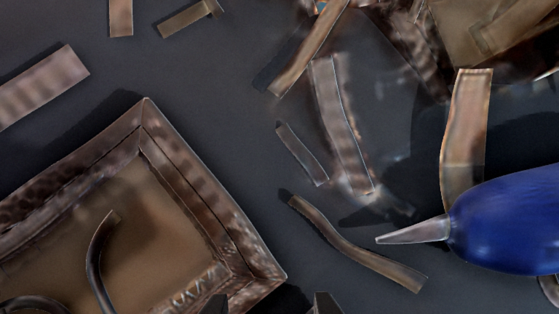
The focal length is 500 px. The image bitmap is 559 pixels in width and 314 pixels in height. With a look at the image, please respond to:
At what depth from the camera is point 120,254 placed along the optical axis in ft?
0.48

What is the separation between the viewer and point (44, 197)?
145 mm

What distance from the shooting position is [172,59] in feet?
0.51

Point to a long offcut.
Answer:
[410, 278]

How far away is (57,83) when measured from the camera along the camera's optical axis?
0.15 m

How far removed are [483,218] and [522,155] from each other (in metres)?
0.04

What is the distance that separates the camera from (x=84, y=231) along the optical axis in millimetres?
148

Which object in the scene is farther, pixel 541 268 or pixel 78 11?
pixel 78 11

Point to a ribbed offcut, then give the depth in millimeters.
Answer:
[19,102], 152 millimeters

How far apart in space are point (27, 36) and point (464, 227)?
143 millimetres

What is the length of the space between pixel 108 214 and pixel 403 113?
9.5cm

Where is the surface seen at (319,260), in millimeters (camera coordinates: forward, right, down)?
(155, 12, 32)

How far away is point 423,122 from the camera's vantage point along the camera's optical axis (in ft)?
0.52

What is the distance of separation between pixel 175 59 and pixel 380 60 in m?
0.06

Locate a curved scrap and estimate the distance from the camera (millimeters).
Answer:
[13, 304], 146 millimeters

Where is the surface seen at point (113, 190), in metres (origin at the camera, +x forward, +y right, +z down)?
(0.149, -0.049, 0.010)

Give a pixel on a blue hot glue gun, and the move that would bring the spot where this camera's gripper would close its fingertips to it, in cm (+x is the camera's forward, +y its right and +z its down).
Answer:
(518, 234), offset (2.6, 6.5, -1.3)

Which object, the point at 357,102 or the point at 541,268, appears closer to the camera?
the point at 541,268

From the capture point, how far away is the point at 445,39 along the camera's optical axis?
0.15 m

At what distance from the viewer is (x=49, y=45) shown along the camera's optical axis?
0.16 metres
